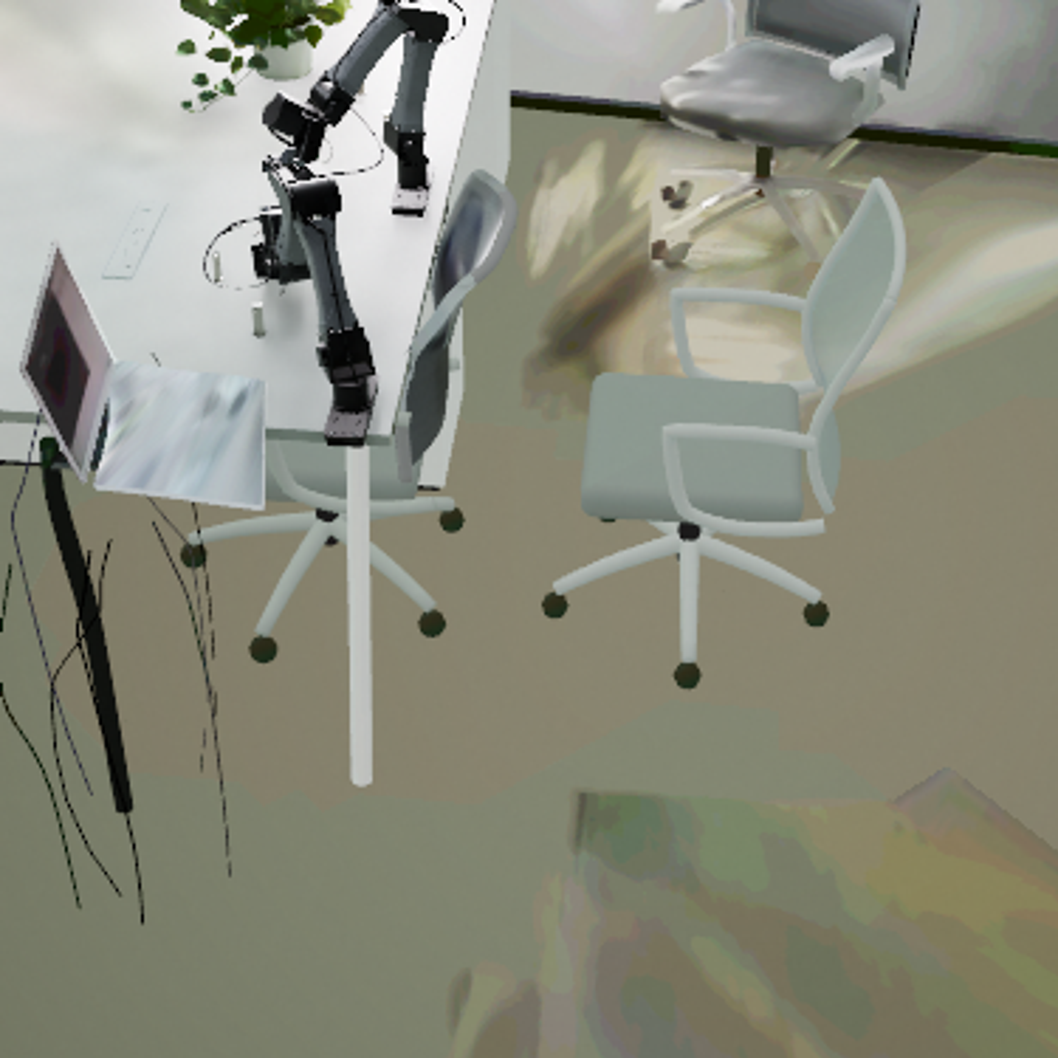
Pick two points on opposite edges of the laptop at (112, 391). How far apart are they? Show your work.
True size ≈ 42.1 cm
Edges: (28, 333), (264, 495)
Size in pixels = sqrt((264 - 28)^2 + (495 - 333)^2) = 286 px
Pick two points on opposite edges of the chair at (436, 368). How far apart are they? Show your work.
True size ≈ 69.7 cm
Edges: (412, 513), (471, 172)
Size in pixels = sqrt((471 - 412)^2 + (513 - 172)^2) = 346 px
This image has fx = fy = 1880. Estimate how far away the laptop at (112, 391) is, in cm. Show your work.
Depth = focal length * true size / size in pixels = 1880 * 42.1 / 286 = 276.7 cm
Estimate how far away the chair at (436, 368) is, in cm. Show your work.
Depth = focal length * true size / size in pixels = 1880 * 69.7 / 346 = 378.7 cm
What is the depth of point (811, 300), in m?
3.943
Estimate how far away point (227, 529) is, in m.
4.056
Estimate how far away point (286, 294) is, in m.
3.651
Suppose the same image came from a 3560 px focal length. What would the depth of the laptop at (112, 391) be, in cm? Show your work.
Depth = focal length * true size / size in pixels = 3560 * 42.1 / 286 = 524.0 cm
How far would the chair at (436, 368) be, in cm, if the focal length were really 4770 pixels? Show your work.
Depth = focal length * true size / size in pixels = 4770 * 69.7 / 346 = 960.9 cm
